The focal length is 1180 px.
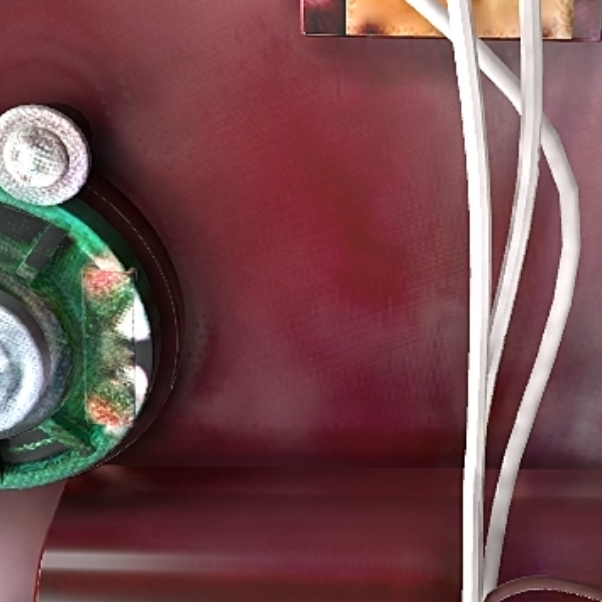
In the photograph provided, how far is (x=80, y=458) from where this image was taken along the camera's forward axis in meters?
0.103

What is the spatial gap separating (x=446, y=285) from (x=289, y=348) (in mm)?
15

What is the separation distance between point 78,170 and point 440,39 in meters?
0.029

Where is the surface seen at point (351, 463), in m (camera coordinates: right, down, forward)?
(0.005, 0.015, 0.108)

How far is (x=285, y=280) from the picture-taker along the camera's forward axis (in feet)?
0.331

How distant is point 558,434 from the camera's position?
0.105 m

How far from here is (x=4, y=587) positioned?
0.116 m

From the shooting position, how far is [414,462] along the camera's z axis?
0.351 feet

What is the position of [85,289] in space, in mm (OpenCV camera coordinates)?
(-17, -1, 96)

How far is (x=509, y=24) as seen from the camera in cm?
8.0

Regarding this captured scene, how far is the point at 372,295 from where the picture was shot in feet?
0.331

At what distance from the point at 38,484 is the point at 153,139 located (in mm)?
31

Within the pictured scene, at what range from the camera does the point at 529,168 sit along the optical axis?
0.235 ft

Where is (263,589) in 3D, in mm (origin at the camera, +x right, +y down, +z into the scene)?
(-3, 23, 97)

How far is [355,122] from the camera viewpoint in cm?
9.5
